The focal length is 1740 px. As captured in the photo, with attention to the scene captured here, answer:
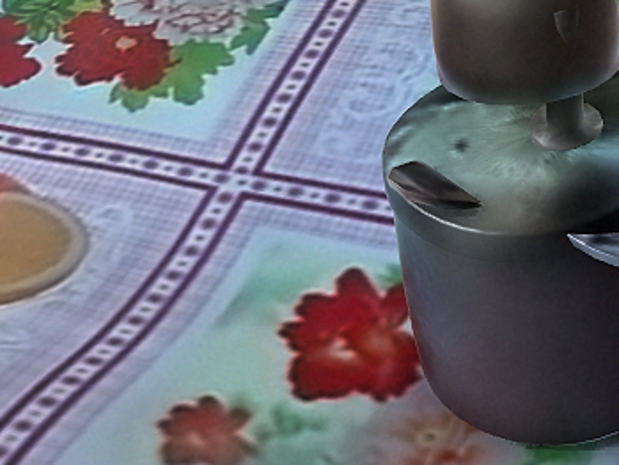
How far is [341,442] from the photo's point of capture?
351mm

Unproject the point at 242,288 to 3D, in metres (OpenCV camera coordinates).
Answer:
(-0.015, 0.013, 0.397)

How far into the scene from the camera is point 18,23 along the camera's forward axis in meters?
0.484

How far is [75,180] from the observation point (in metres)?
0.432

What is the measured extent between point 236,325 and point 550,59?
0.105m

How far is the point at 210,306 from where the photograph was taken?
0.392 m

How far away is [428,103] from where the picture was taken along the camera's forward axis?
1.158 feet

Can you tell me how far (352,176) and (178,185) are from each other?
0.140ft

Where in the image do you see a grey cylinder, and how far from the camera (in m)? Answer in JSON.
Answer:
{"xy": [531, 302], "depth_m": 0.325}

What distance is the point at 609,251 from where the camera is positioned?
1.013ft

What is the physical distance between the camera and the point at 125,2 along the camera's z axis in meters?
0.486

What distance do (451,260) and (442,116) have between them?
3.6 cm

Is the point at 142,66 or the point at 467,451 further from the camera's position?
the point at 142,66

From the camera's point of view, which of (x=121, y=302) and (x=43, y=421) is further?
(x=121, y=302)

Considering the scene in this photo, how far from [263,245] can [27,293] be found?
5.5 cm

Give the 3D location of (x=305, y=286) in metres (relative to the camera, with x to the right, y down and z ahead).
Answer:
(-0.001, 0.012, 0.395)

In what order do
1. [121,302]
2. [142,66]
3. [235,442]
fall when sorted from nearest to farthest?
[235,442], [121,302], [142,66]

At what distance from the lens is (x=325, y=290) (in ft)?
1.292
